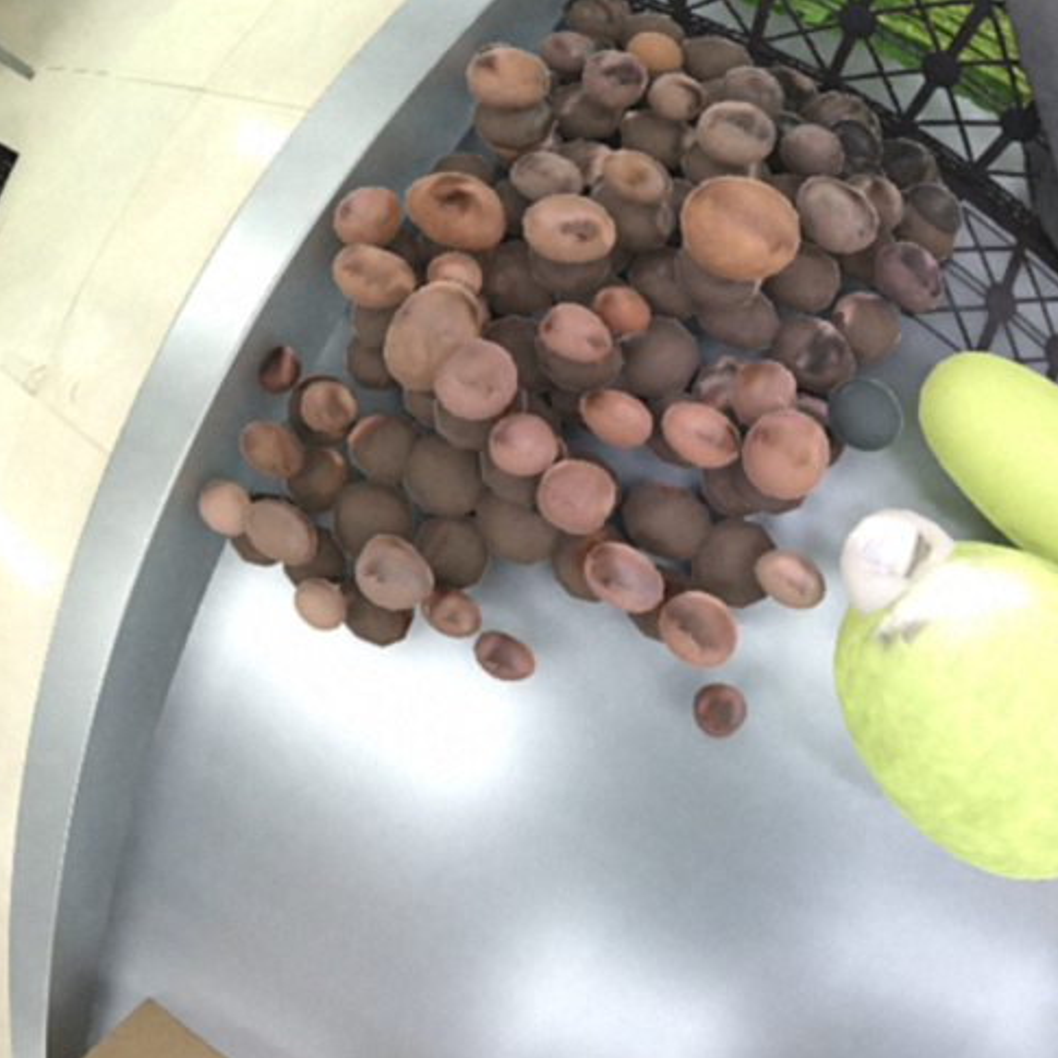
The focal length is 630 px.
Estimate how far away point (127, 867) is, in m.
0.313
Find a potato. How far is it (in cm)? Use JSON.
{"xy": [378, 572], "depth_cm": 22.6}
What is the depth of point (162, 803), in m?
0.304
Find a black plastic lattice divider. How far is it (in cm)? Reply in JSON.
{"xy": [980, 186], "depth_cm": 22.9}
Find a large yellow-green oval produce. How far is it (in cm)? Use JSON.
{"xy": [939, 705], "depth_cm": 16.5}
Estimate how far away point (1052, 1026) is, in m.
0.256
